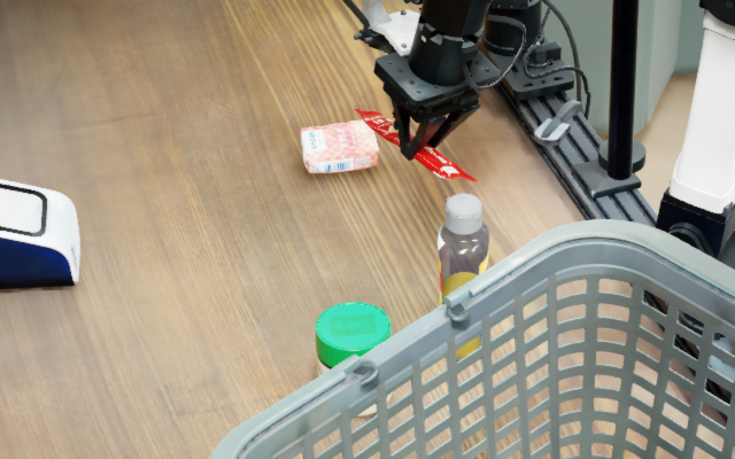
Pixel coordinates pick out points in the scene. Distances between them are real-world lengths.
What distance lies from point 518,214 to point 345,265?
0.190 m

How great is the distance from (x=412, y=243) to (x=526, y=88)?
0.246 m

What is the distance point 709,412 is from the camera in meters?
1.801

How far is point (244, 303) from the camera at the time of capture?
1937mm

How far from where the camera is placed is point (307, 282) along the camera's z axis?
6.430ft

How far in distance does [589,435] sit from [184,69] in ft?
2.636

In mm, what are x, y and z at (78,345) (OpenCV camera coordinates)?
(-270, 109, 1894)

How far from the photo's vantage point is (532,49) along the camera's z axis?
2.162m

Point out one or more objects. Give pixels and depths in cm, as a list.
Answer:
- red coffee stick packet (435,160): 187.8 cm
- pink tissue pack (348,150): 208.5 cm
- grey plastic basket (704,288): 151.4 cm

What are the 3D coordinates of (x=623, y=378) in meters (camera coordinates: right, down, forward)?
(0.203, 0.118, 1.614)

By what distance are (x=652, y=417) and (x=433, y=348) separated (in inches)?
8.77

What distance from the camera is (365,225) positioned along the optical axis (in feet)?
6.659

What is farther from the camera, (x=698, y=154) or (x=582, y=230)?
(x=698, y=154)

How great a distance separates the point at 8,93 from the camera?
7.332ft

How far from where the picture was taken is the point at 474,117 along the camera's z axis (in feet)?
7.138

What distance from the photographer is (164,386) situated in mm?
1847

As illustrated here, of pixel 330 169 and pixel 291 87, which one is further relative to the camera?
pixel 291 87

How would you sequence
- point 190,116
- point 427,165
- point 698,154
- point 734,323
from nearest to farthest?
point 734,323 < point 698,154 < point 427,165 < point 190,116
